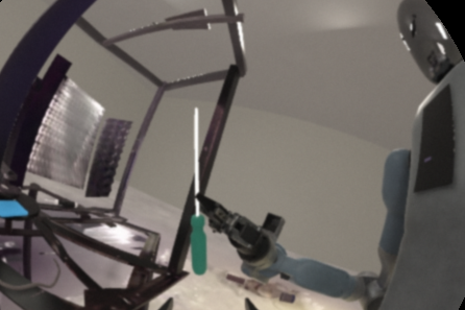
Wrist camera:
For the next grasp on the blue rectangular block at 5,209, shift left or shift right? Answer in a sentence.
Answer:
That's left.
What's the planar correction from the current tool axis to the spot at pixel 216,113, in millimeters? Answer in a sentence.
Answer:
You'd go 9 millimeters right and 195 millimeters up.
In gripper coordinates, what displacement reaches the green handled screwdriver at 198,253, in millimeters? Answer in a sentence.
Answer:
Move 18 millimeters left, 33 millimeters down and 138 millimeters forward.
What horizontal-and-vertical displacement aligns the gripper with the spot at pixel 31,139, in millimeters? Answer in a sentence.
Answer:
Go 386 millimeters left and 152 millimeters up.
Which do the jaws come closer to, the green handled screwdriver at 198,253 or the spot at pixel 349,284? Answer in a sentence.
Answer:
Closer one's the green handled screwdriver at 198,253.
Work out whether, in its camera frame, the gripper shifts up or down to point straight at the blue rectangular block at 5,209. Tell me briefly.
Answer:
Up, toward the blue rectangular block at 5,209.
